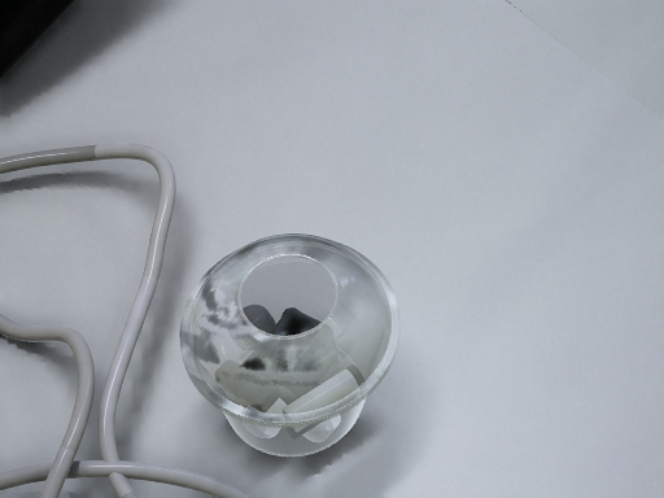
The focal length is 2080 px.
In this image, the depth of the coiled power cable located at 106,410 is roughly 99.4 centimetres.
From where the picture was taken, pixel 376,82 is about 114.9 centimetres away.
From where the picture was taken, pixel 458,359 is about 105.1 centimetres away.
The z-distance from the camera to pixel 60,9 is 116.5 centimetres.
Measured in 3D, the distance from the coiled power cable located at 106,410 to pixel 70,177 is 17.2 centimetres.
